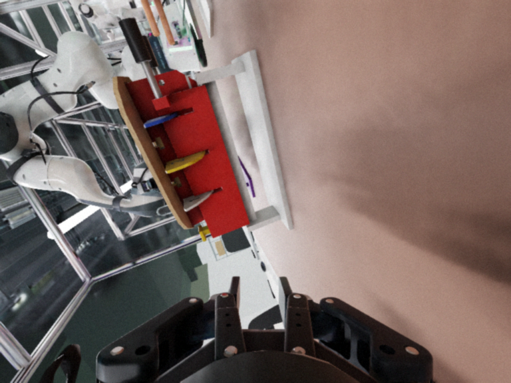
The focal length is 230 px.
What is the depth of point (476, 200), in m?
0.116
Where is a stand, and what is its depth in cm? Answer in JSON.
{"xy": [227, 175], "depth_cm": 43.6}
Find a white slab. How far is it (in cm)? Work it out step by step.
Location: (195, 201)
Edges: (183, 206), (213, 191)
Apparent size = √((213 - 183)² + (206 - 191)²) = 34 px
Physical size ≈ 6.3 cm
Depth = focal length × physical size / apparent size = 230 × 6.3 / 34 = 42.6 cm
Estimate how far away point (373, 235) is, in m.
0.213
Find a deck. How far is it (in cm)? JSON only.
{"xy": [125, 100], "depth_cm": 32.5}
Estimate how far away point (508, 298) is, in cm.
11.8
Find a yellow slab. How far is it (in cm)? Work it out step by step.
Location: (169, 167)
Edges: (165, 168), (203, 155)
Apparent size = √((203 - 165)² + (168 - 155)²) = 40 px
Physical size ≈ 6.5 cm
Depth = focal length × physical size / apparent size = 230 × 6.5 / 40 = 37.4 cm
